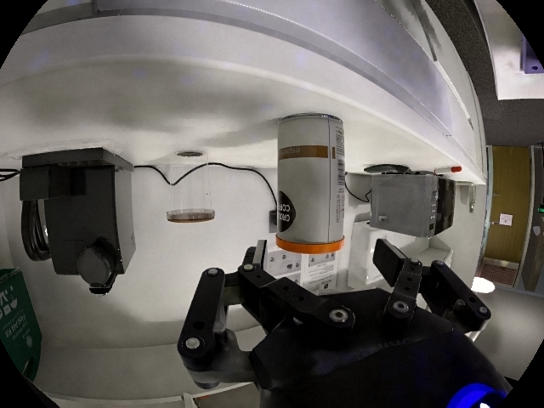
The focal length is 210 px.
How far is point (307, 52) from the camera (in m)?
0.125
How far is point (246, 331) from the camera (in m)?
0.754
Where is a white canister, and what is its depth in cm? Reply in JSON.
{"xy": [301, 159], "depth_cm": 18.6}
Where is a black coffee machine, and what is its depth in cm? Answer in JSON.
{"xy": [105, 218], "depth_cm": 30.3}
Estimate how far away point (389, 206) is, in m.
0.770
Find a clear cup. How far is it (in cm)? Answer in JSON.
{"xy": [185, 207], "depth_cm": 36.0}
